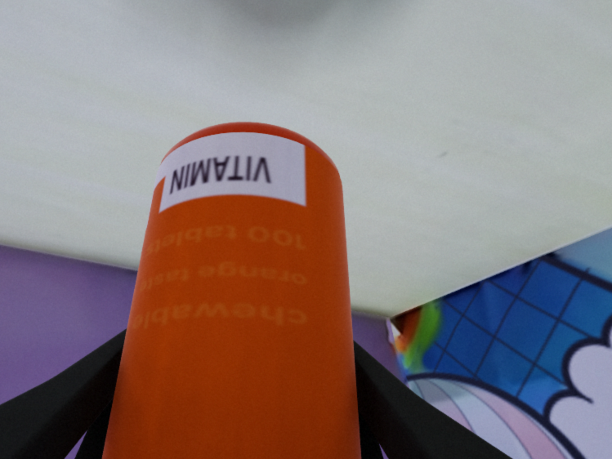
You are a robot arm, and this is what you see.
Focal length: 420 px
straight-line distance point [319, 351] to the orange pill bottle @ [267, 410] = 1.5 centimetres.
straight-line distance point [298, 163] to point [110, 387] = 6.4 centimetres.
depth at the orange pill bottle @ [267, 410] = 6.9 centimetres.
estimated depth of point [262, 325] = 7.6 centimetres.
